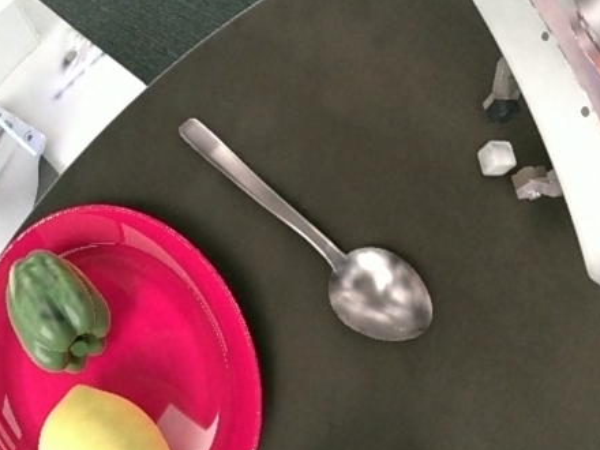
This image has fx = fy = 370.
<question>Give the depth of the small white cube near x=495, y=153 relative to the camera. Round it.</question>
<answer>21 cm</answer>
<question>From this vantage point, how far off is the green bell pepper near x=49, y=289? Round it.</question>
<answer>14 cm</answer>
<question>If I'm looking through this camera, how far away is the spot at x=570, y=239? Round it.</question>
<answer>22 cm</answer>
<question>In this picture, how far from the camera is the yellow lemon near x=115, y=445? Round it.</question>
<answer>12 cm</answer>
